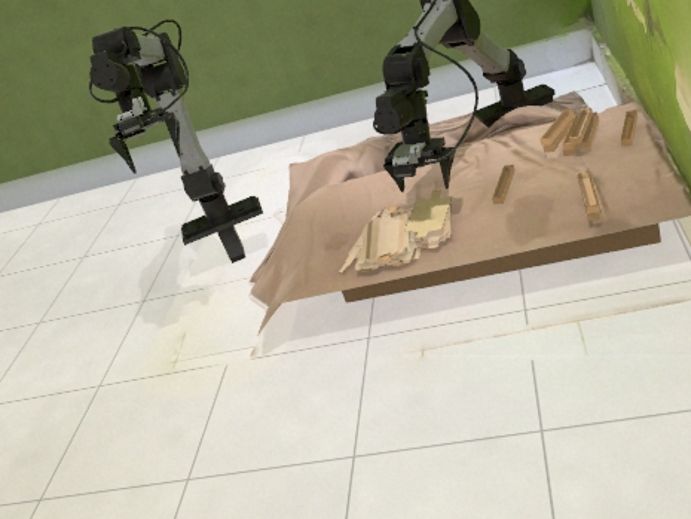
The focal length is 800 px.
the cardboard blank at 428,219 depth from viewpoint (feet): 5.4
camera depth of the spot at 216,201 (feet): 6.4
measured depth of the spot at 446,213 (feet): 5.4
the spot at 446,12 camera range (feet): 5.5
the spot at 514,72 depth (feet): 6.4
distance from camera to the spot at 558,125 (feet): 5.9
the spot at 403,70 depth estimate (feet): 5.1
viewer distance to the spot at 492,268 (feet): 5.4
